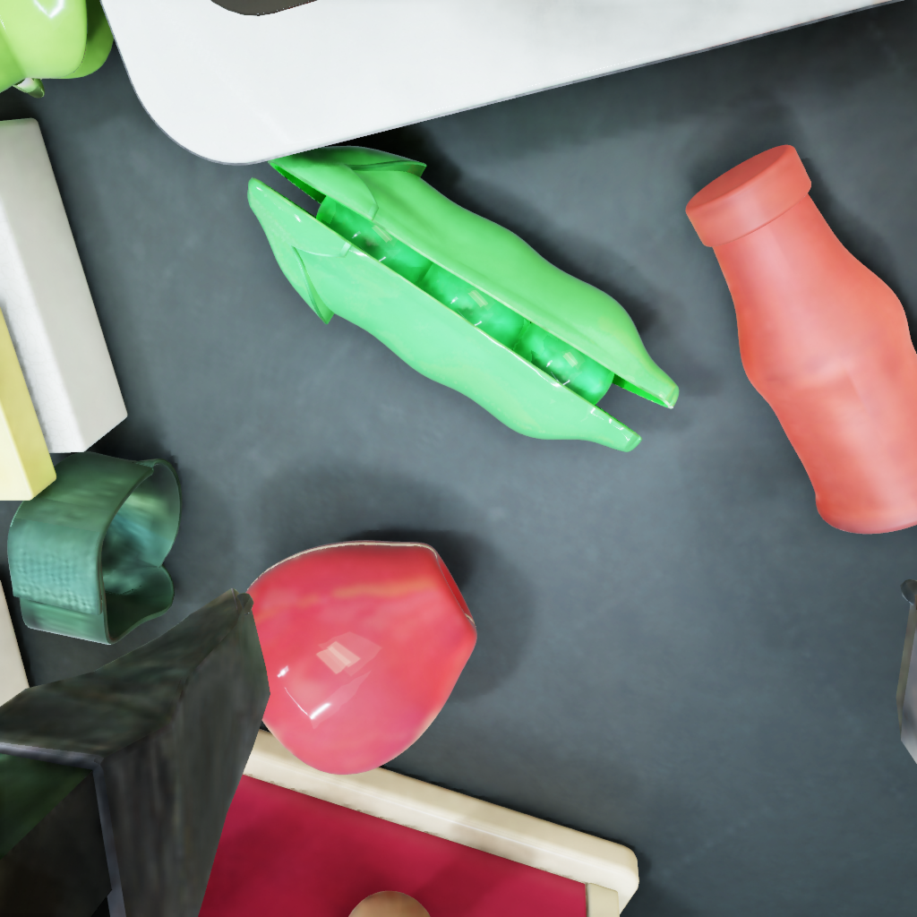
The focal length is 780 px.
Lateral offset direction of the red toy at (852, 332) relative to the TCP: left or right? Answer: Right
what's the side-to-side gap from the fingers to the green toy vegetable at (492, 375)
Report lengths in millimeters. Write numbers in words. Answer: Left: five millimetres
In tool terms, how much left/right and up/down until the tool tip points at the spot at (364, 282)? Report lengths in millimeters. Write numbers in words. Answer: Left: twenty-nine millimetres, then up: eight millimetres
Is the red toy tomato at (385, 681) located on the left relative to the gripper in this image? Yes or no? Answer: Yes
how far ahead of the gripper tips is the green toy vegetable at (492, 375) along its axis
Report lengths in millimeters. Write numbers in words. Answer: Seventy-nine millimetres
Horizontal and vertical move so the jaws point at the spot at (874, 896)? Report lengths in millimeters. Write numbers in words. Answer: Right: one hundred nineteen millimetres, then down: one hundred eighty-nine millimetres
